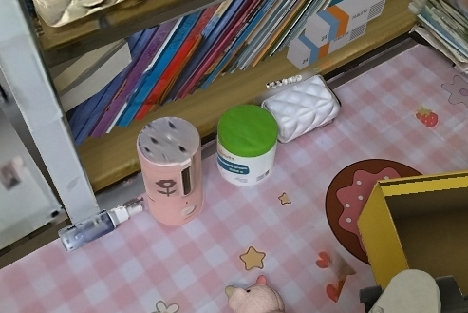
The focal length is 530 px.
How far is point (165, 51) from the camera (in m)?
0.747
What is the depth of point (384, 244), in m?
0.673
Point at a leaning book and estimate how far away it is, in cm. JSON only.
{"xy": [212, 25], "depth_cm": 77.1}
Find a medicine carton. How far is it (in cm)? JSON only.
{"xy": [326, 25], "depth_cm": 86.0}
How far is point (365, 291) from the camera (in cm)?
33.7
